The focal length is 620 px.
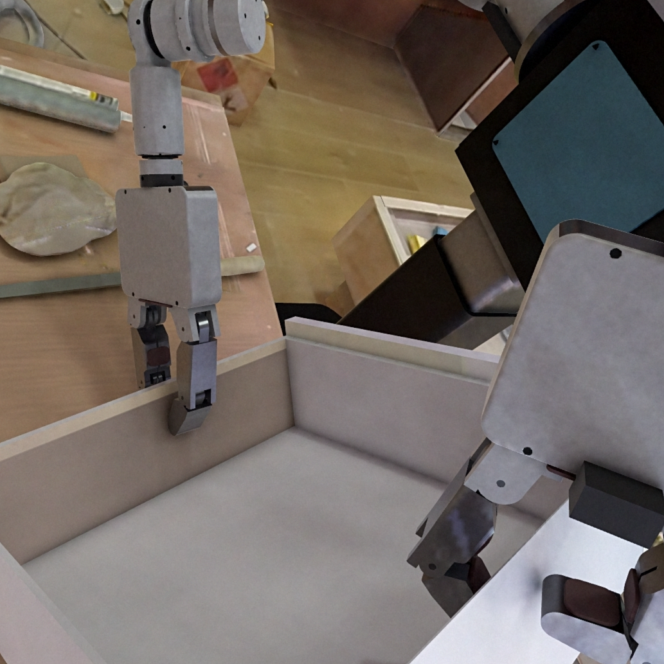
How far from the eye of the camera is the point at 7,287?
0.762 metres

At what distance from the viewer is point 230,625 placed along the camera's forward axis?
52.2cm

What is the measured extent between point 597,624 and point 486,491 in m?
0.106

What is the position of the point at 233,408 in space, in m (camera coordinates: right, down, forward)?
(-0.127, 0.098, 0.789)

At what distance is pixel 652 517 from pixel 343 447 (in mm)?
514

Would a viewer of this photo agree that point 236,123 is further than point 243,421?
Yes

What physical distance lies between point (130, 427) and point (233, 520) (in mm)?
154

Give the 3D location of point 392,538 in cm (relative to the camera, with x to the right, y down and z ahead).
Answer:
(5.9, 20.3, 61.6)

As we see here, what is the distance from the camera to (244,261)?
0.976 meters

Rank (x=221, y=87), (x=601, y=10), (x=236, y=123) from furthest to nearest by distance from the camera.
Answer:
(x=236, y=123) > (x=221, y=87) > (x=601, y=10)

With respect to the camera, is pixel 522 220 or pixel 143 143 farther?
pixel 522 220

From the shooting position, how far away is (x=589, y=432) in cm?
33.3

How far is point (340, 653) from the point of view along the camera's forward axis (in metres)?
0.486

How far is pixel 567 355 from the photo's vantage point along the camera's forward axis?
321 mm

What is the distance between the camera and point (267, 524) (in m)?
0.655

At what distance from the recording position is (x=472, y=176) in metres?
0.842

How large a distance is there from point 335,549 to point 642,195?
0.484 metres
